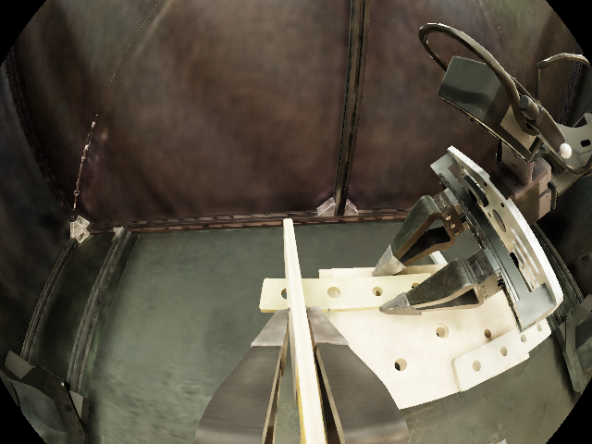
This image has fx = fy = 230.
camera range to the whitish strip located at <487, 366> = 11 cm.
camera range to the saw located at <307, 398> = 6 cm.
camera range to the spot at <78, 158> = 28 cm.
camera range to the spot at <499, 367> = 11 cm.
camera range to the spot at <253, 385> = 7 cm.
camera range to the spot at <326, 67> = 25 cm.
